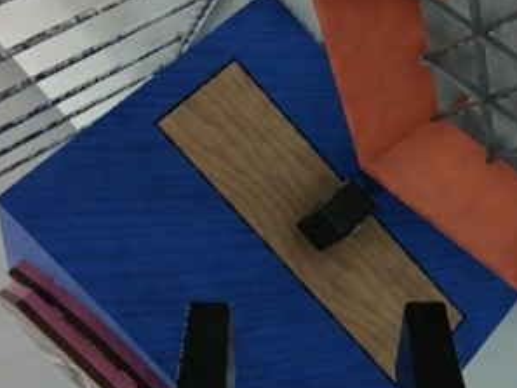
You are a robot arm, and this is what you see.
[request] is the sieve near [383, 107] left of the jaws
[reply] No
[request] Fingertips to the striped brown disc near [32, 314], what's the distance?
[reply] 130 millimeters
[request] Verify: TCP axis passes within 20 millimeters of pixel [397, 126].
[reply] No
[request] Find the depth of the sieve near [383, 107].
[reply] 197 millimeters
